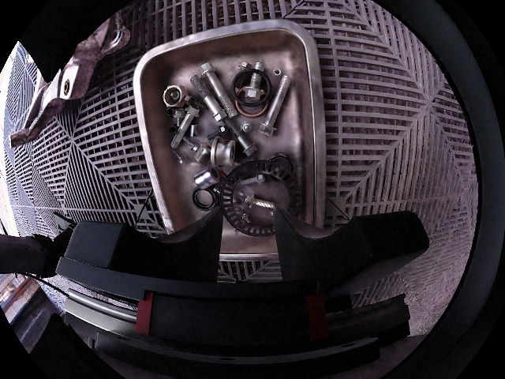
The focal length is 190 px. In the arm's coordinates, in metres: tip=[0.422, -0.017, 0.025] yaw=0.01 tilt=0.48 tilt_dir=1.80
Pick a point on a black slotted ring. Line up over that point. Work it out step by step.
Black slotted ring: pixel (222, 191)
Where the gripper would land: (255, 171)
Offset right in the picture ≈ -0.038 m
Offset up in the picture ≈ -0.019 m
Picture right, in the arm's axes = (cos(yaw), sin(yaw)) = (cos(0.01), sin(0.01)) = (1.000, 0.010)
Picture up, in the arm's axes = (-sin(yaw), cos(yaw)) = (-0.010, 1.000)
Move = offset right * picture right + offset up * picture up = -0.038 * (1.000, 0.010) + (-0.019) * (-0.010, 1.000) = (-0.038, -0.019) m
Target = tip + move = (0.422, -0.017) + (-0.038, -0.019) = (0.384, -0.036) m
Length of the move = sqrt((-0.038)^2 + (-0.019)^2) = 0.042 m
Lined up before moving (within 0.02 m)? 0.042 >= 0.02, so no
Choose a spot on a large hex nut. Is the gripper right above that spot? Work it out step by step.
Large hex nut: pixel (170, 88)
Where the gripper would land: (255, 171)
Offset right in the picture ≈ -0.089 m
Offset up in the picture ≈ 0.103 m
Picture right, in the arm's axes = (cos(yaw), sin(yaw)) = (cos(0.01), sin(0.01)) = (1.000, 0.010)
Picture up, in the arm's axes = (-sin(yaw), cos(yaw)) = (-0.010, 1.000)
Move = offset right * picture right + offset up * picture up = -0.089 * (1.000, 0.010) + 0.103 * (-0.010, 1.000) = (-0.090, 0.102) m
Target = tip + move = (0.422, -0.017) + (-0.090, 0.102) = (0.332, 0.085) m
Length of the move = sqrt((-0.090)^2 + 0.102^2) = 0.136 m
Lined up (within 0.02 m)? 0.136 >= 0.02, so no
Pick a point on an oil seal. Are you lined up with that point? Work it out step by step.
Oil seal: pixel (283, 155)
Where the gripper would land: (255, 171)
Offset right in the picture ≈ 0.030 m
Offset up in the picture ≈ 0.022 m
Picture right, in the arm's axes = (cos(yaw), sin(yaw)) = (cos(0.01), sin(0.01)) = (1.000, 0.010)
Picture up, in the arm's axes = (-sin(yaw), cos(yaw)) = (-0.010, 1.000)
Move = offset right * picture right + offset up * picture up = 0.030 * (1.000, 0.010) + 0.022 * (-0.010, 1.000) = (0.030, 0.022) m
Target = tip + move = (0.422, -0.017) + (0.030, 0.022) = (0.452, 0.005) m
Length of the move = sqrt(0.030^2 + 0.022^2) = 0.037 m
Lined up (within 0.02 m)? 0.037 >= 0.02, so no
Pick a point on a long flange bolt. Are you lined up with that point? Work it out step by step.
Long flange bolt: pixel (223, 97)
Where the gripper would land: (255, 171)
Offset right in the picture ≈ -0.029 m
Offset up in the picture ≈ 0.084 m
Picture right, in the arm's axes = (cos(yaw), sin(yaw)) = (cos(0.01), sin(0.01)) = (1.000, 0.010)
Picture up, in the arm's axes = (-sin(yaw), cos(yaw)) = (-0.010, 1.000)
Move = offset right * picture right + offset up * picture up = -0.029 * (1.000, 0.010) + 0.084 * (-0.010, 1.000) = (-0.030, 0.084) m
Target = tip + move = (0.422, -0.017) + (-0.030, 0.084) = (0.392, 0.067) m
Length of the move = sqrt((-0.030)^2 + 0.084^2) = 0.089 m
Lined up (within 0.02 m)? 0.089 >= 0.02, so no
